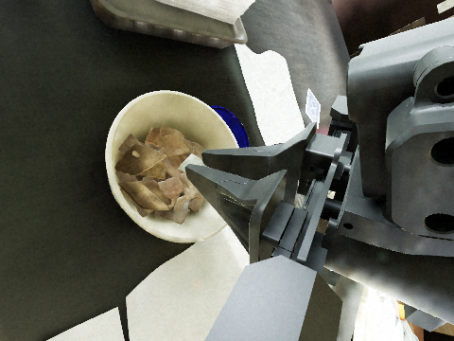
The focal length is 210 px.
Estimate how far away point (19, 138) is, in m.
0.14
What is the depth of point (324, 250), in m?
0.09
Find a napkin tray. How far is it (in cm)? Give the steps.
Position in the image: (204, 26)
Opposite edges: (91, 6), (246, 35)
Apparent size = √((246 − 91)² + (35 − 6)²) = 158 px
True size ≈ 19.1 cm
Distance = focal length × true size / apparent size = 210 × 19.1 / 158 = 25.4 cm
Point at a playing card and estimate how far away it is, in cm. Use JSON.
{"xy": [315, 108], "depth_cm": 53.4}
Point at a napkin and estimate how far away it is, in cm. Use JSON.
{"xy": [275, 101], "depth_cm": 39.7}
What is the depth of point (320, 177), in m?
0.12
